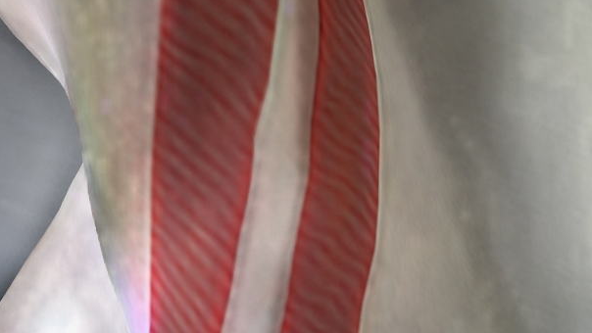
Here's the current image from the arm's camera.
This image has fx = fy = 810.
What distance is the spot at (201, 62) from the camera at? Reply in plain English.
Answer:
Approximately 8 centimetres.
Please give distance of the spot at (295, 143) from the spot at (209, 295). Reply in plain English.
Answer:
My estimate is 2 centimetres.
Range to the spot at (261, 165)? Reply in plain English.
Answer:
It's about 9 centimetres away.
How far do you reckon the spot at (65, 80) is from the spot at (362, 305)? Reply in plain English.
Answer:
It comes to 5 centimetres.
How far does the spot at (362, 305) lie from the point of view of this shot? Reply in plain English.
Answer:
The camera is 11 centimetres from the spot at (362, 305).
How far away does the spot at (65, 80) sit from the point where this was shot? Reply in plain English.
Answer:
It's about 10 centimetres away.
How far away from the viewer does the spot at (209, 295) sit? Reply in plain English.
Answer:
The camera is 9 centimetres from the spot at (209, 295).
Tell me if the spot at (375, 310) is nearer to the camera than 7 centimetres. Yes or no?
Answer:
No
